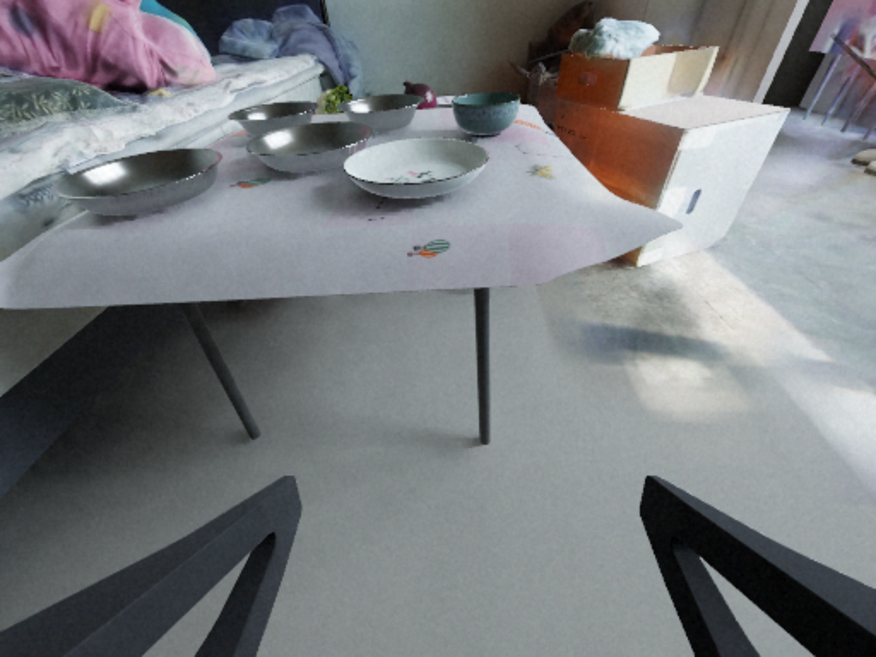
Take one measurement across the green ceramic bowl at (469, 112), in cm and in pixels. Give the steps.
True size ≈ 9.9 cm
Edges: (453, 115), (516, 115)
Size in pixels = 516 − 453 = 63 px
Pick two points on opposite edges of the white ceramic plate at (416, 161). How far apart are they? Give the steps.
True size ≈ 16.7 cm
Edges: (344, 168), (482, 168)
Size in pixels = 482 − 344 = 138 px
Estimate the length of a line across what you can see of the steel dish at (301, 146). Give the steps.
True size ≈ 15.8 cm
Edges: (251, 153), (367, 141)
Size in pixels = √((367 − 251)² + (153 − 141)²) = 117 px
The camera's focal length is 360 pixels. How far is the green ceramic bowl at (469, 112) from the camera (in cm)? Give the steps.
Distance = focal length × true size / size in pixels = 360 × 9.9 / 63 = 56.6 cm
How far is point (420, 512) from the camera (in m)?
0.605
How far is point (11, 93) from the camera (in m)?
0.576
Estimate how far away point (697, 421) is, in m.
0.708
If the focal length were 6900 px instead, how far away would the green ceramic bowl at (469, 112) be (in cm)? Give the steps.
Distance = focal length × true size / size in pixels = 6900 × 9.9 / 63 = 1084.3 cm
